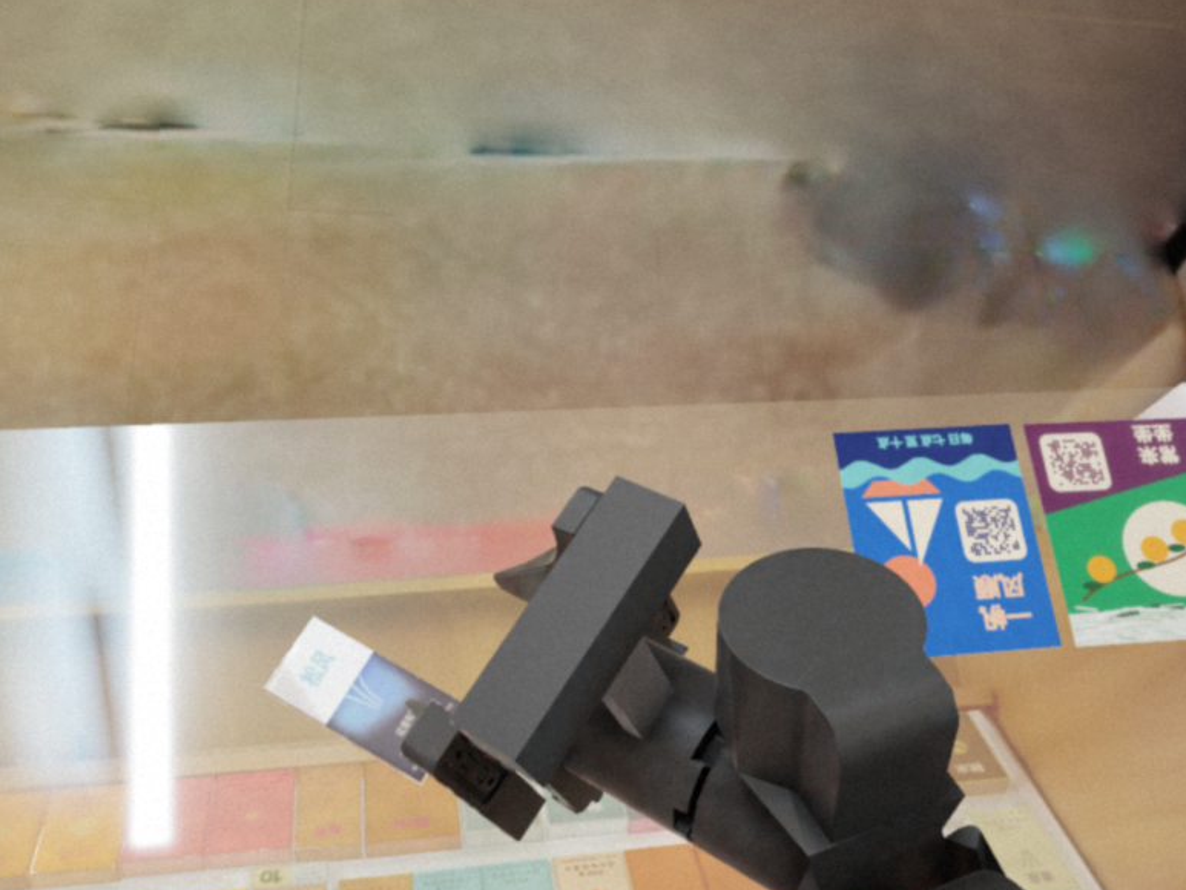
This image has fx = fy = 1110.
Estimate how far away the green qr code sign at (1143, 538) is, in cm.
71.4
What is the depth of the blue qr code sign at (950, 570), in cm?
69.7
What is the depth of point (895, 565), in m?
0.66
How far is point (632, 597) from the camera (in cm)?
32.3
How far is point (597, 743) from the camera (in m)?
0.38
